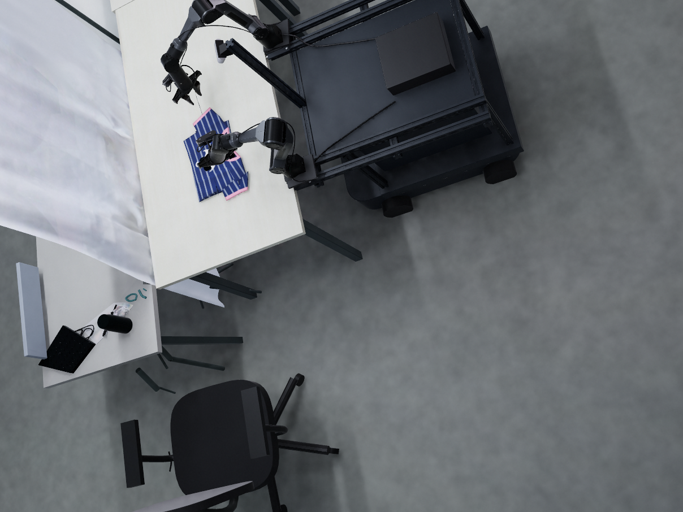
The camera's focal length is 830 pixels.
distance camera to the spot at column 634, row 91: 3.54 meters
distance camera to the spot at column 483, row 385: 3.54 meters
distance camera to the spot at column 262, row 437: 3.13 meters
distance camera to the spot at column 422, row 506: 3.53 meters
